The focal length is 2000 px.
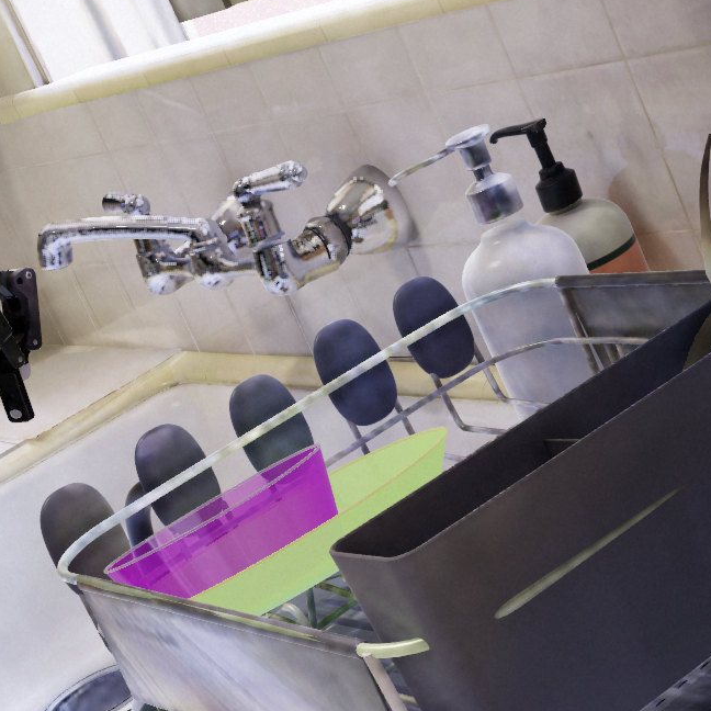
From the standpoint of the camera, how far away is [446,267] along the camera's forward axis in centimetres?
142.1

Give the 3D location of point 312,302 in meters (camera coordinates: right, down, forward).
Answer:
(-0.035, -0.043, 1.620)

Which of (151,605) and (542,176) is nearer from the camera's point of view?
(151,605)

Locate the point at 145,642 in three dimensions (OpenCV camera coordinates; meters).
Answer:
(-0.095, 0.129, 0.901)

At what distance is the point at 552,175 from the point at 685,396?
46.6 cm

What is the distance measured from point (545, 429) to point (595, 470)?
6.1cm

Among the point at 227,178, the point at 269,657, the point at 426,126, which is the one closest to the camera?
the point at 269,657

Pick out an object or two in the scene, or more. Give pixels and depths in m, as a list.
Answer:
- faucet spout (48, 249): 1.555 m

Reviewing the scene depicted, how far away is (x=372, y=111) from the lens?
4.587 feet

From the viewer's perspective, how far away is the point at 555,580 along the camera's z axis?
27.88 inches

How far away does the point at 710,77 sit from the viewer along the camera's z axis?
1.093 m

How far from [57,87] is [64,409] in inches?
11.72

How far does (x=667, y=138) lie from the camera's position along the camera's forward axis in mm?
1149

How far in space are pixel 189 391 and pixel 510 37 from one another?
0.701 meters

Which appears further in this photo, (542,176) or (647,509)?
(542,176)

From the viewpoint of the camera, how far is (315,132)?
147.8cm

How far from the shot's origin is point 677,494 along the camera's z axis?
28.98 inches

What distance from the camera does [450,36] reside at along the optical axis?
1276 mm
